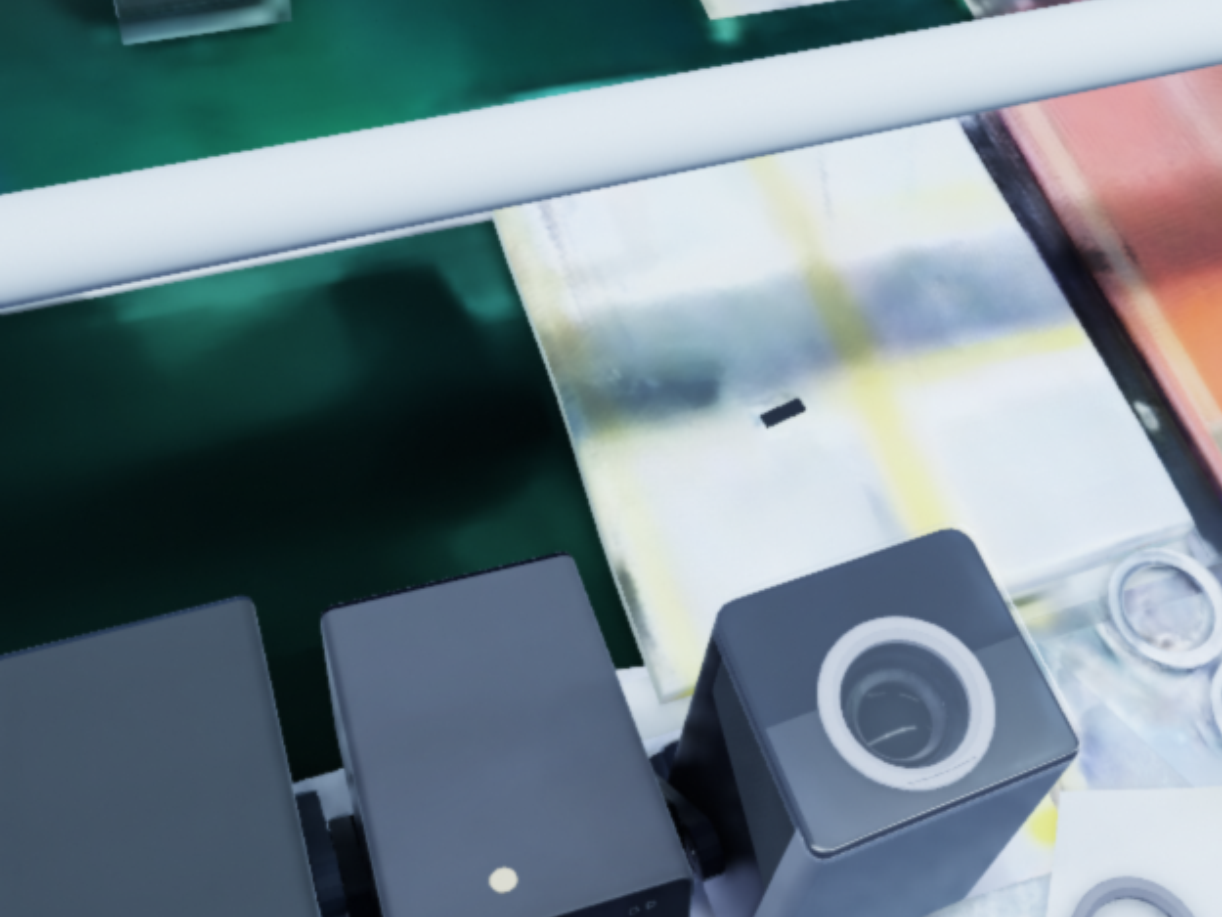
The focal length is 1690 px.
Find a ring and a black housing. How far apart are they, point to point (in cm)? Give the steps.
Ring: pixel (1219, 601), depth ≈ 114.3 cm
Black housing: pixel (829, 779), depth ≈ 76.8 cm
Offset in the image plane ≈ 28.1 cm
Depth offset = 114.3 - 76.8 = 37.5 cm
Total distance = √(offset in the image plane² + depth offset²) = √(28.1² + 37.5²) = 46.9 cm
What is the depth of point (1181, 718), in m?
1.10
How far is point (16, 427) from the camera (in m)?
1.10
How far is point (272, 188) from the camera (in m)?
0.47
